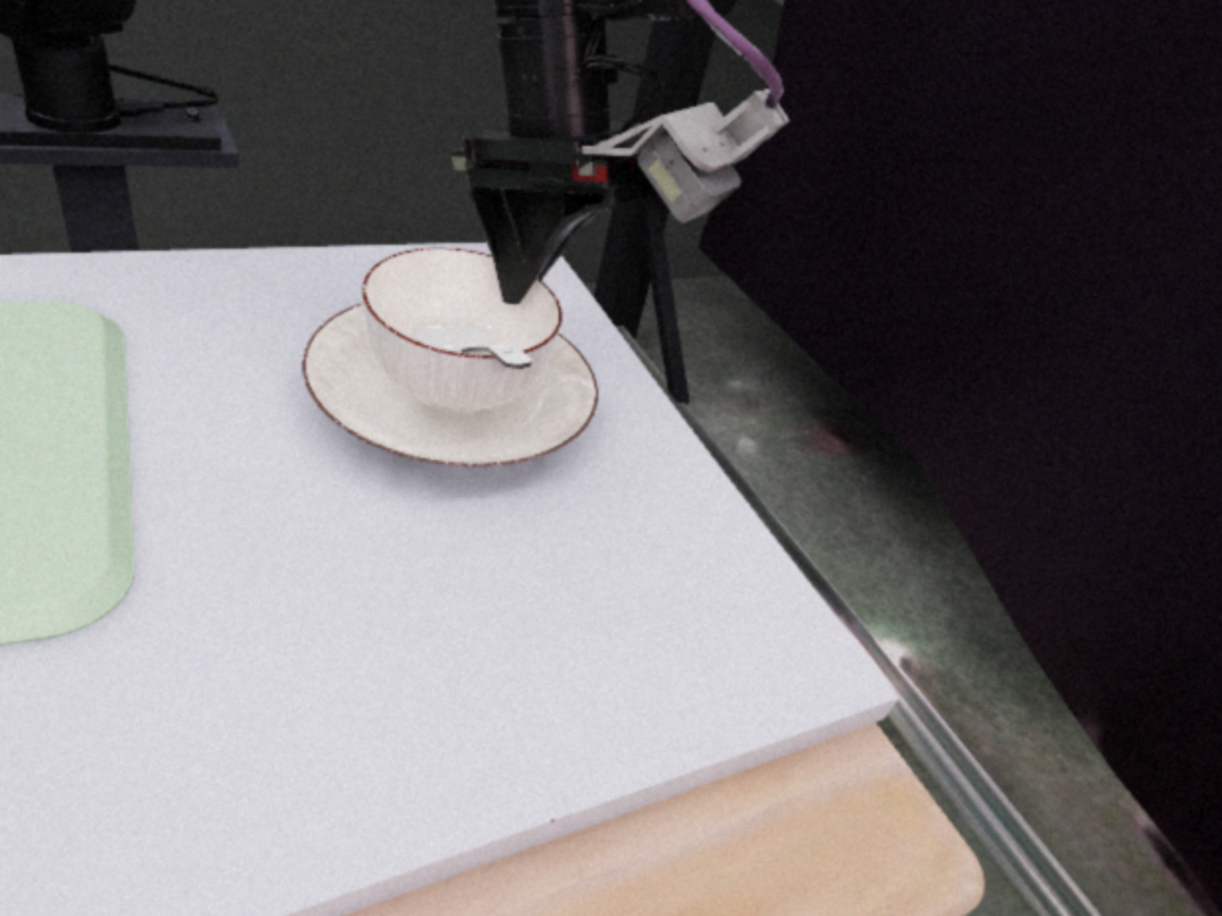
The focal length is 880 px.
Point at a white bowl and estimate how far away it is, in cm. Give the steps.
Position in the image: (401, 301)
Endpoints: (363, 281), (542, 371)
Size in pixels = √((542 − 363)² + (371 − 281)²) = 200 px
Physical size ≈ 11.4 cm
Distance from the camera = focal length × physical size / size in pixels = 880 × 11.4 / 200 = 50.2 cm
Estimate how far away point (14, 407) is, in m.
0.469
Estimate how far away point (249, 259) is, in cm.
64.4
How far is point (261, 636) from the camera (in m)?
0.415
